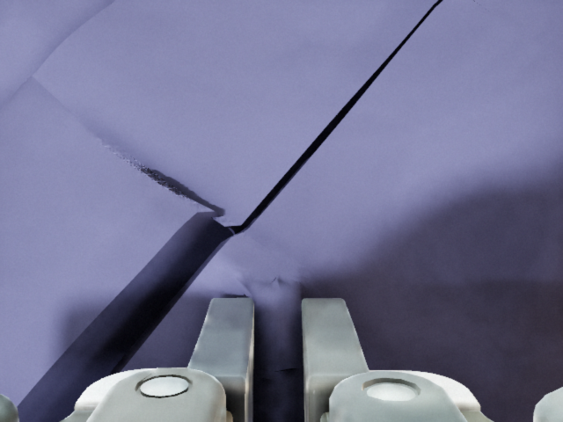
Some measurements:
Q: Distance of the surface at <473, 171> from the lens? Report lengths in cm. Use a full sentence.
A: The camera is separated from the surface at <473, 171> by 13 cm.
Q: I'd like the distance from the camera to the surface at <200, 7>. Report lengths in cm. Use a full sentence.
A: The distance between the lens and the surface at <200, 7> is 16 cm.
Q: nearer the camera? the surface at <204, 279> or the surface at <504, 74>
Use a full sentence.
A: Depth-wise, of the surface at <204, 279> and the surface at <504, 74>, the nearer is the surface at <204, 279>.
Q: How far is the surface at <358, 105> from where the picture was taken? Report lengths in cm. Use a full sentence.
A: The photo places the surface at <358, 105> at a depth of 13 cm.
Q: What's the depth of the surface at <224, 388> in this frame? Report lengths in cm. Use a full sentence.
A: From where the picture was taken, the surface at <224, 388> is about 7 cm away.
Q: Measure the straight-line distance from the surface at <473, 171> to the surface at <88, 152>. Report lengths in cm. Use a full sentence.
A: The surface at <473, 171> and the surface at <88, 152> sit about 8 cm from each other.
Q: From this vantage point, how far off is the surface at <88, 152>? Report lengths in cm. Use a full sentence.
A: The camera sees the surface at <88, 152> at a depth of 13 cm.
